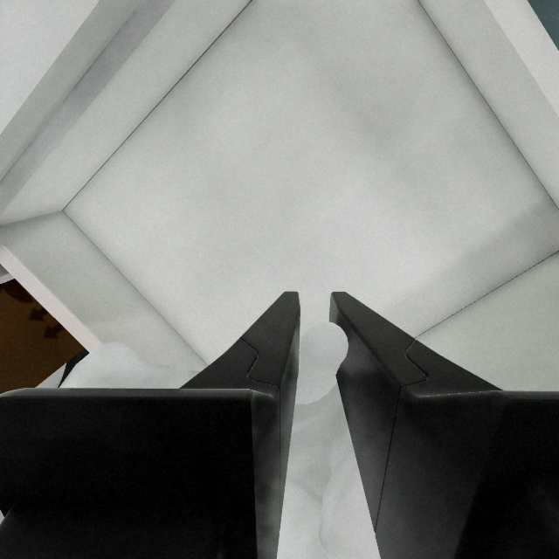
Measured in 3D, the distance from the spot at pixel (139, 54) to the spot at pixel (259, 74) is 92 millimetres.
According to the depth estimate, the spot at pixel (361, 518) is 119 millimetres from the camera.
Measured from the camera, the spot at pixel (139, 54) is 230 millimetres away.
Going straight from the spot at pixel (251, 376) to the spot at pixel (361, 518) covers 86 millimetres.
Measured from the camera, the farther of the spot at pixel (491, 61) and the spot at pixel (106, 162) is the spot at pixel (106, 162).
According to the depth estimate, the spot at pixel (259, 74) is 288 millimetres from the camera.
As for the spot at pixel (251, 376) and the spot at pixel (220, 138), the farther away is the spot at pixel (220, 138).
